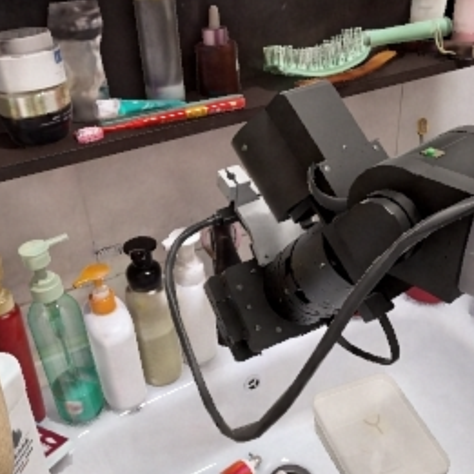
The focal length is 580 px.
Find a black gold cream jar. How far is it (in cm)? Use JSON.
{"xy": [20, 131], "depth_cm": 57.5}
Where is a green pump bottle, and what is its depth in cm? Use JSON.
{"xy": [69, 385], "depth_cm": 69.6}
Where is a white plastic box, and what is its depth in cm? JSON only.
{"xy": [380, 420], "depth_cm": 79.5}
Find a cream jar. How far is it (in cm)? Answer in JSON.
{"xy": [44, 66], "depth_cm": 55.5}
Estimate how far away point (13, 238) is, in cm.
72.3
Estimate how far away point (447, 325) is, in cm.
84.3
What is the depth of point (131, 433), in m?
0.761
